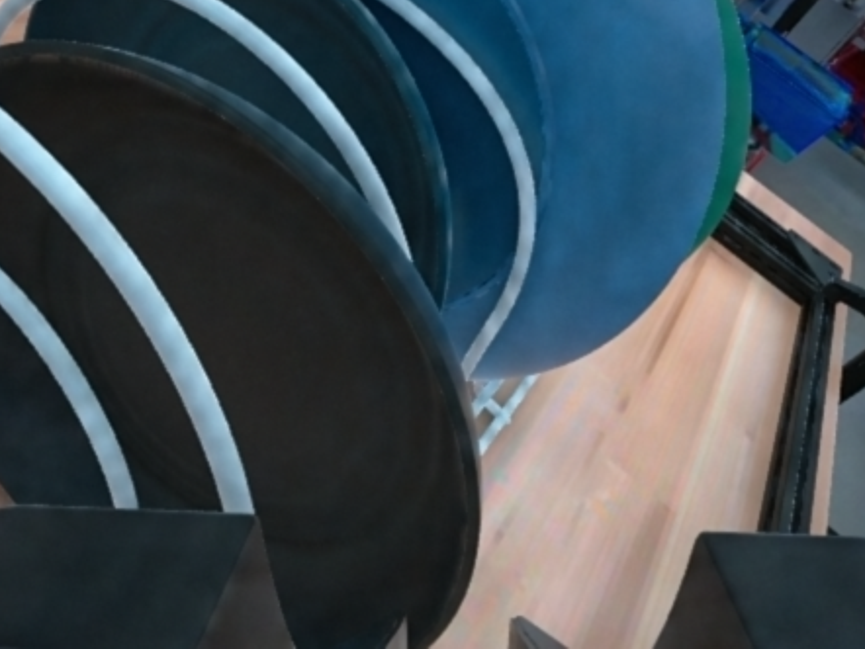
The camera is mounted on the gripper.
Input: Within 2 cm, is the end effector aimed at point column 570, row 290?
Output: nope
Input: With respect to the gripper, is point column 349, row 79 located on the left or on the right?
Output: left
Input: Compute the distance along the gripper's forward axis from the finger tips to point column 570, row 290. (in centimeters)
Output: 13.1 cm
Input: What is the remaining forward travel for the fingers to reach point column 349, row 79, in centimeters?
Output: 14.3 cm
